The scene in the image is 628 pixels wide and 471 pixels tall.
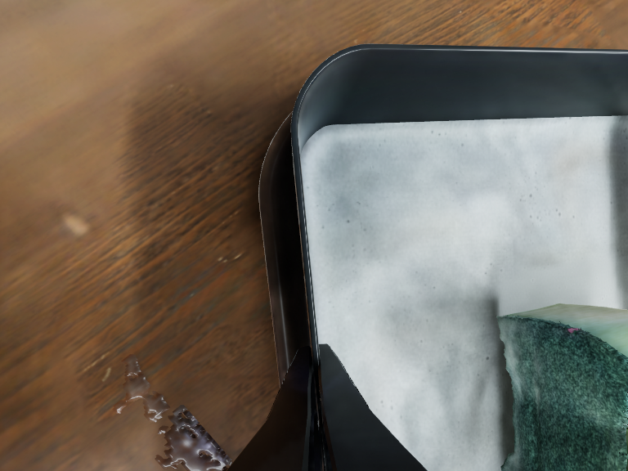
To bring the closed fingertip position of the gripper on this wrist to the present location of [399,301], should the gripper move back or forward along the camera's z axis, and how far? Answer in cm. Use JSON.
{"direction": "forward", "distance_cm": 3.0}

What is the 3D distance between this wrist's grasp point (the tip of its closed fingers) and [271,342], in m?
0.04

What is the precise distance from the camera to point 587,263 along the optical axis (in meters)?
0.14

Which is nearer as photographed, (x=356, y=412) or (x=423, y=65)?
(x=356, y=412)

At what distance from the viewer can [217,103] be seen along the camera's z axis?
0.13 metres

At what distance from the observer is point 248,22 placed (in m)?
0.13

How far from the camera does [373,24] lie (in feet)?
0.46

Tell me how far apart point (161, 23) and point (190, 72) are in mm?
21

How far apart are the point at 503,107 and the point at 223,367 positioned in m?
0.15

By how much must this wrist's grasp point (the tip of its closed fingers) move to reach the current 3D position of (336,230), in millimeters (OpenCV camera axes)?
(7, -41, 25)

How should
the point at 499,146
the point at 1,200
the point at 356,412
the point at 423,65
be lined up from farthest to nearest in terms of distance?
the point at 499,146 > the point at 1,200 > the point at 423,65 > the point at 356,412

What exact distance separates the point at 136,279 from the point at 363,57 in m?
0.11

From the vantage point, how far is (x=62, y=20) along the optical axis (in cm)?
11.8

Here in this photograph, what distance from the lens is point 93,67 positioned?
0.393 feet

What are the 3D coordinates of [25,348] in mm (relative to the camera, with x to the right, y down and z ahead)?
(-102, 40, 115)

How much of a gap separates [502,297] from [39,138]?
18.8 centimetres

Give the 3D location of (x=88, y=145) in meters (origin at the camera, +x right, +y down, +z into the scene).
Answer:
(-0.083, -0.033, 0.119)

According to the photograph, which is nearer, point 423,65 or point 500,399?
point 423,65

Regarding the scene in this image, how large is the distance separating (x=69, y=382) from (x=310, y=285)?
4.06 inches

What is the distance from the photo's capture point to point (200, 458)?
12.5 centimetres

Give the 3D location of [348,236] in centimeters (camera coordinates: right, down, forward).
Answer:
(1.3, 0.0, 12.1)

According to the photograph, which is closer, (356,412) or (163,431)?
(356,412)

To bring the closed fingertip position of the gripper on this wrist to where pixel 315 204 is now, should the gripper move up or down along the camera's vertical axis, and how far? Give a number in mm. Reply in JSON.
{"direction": "up", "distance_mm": 50}

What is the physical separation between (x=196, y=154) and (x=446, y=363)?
0.418ft

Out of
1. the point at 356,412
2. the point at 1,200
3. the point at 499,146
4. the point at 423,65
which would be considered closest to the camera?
the point at 356,412

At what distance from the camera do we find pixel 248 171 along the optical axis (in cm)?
13.0

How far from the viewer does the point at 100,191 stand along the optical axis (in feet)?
0.39
